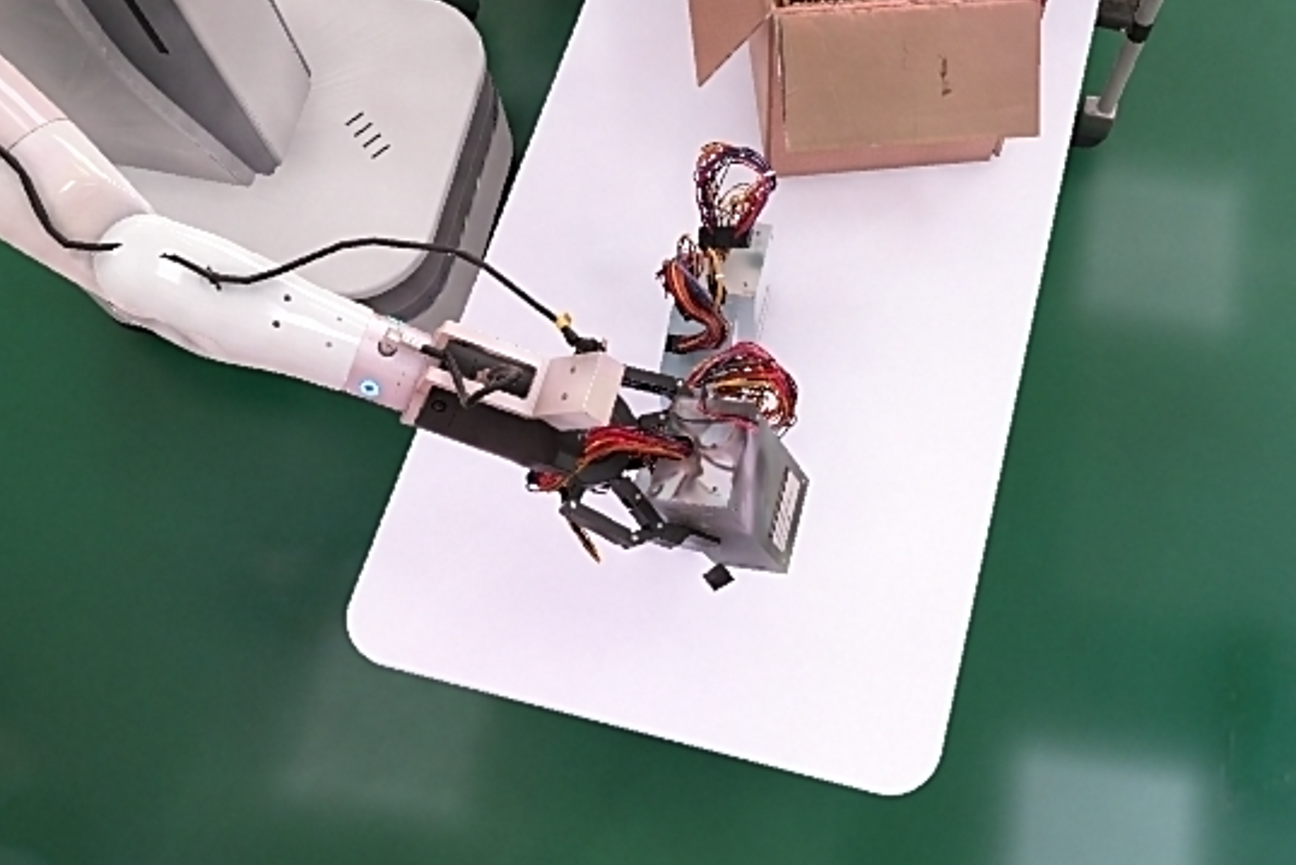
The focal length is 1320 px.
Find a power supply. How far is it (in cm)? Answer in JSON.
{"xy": [694, 314], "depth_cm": 112.8}
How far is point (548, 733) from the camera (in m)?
1.802
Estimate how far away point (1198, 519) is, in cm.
196.8
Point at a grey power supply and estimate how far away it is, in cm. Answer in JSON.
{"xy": [733, 461], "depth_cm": 94.6}
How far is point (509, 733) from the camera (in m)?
1.799
